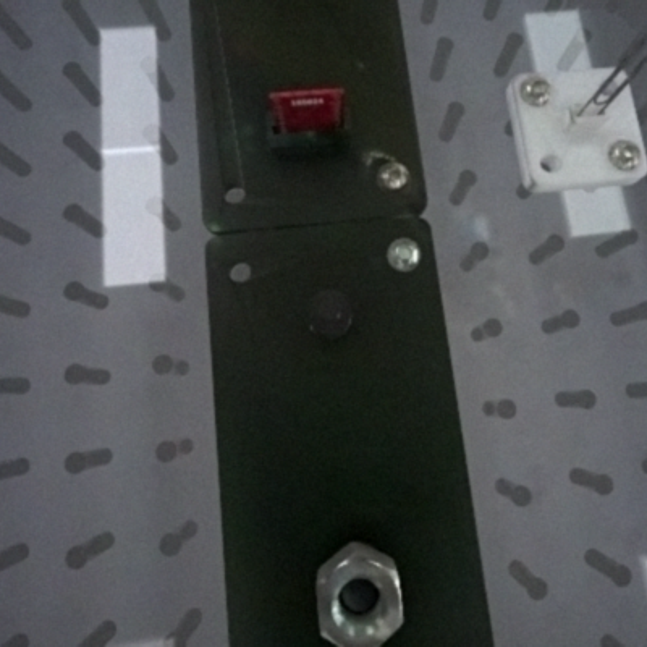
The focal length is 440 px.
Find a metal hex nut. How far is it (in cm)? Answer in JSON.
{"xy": [384, 613], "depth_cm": 10.0}
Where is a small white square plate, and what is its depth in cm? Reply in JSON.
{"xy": [594, 143], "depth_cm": 14.3}
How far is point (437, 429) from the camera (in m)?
0.128
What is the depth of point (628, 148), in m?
0.142
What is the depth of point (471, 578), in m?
0.122
